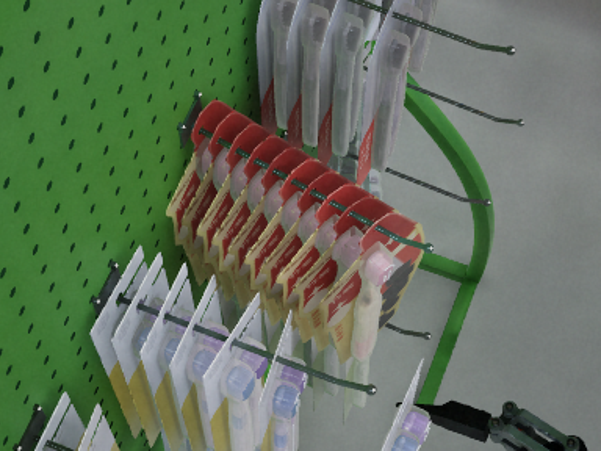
Work out whether the point at (475, 450) or the pack at (349, 35) is the more distant one. The point at (475, 450).
By how much does the camera's distance to the point at (138, 234) exceed its distance to the point at (17, 133)? Measure in centimetres. 24.7 centimeters.
Next: the point at (282, 285) or the point at (595, 406), which is closer to the camera? The point at (282, 285).
If I'm looking through this camera, how far away is the point at (351, 414)? Measure in centimetres. 164.7 centimeters.
Along the viewing direction, how far away is the point at (326, 119)? Measure in centimetres. 106.4 centimeters.
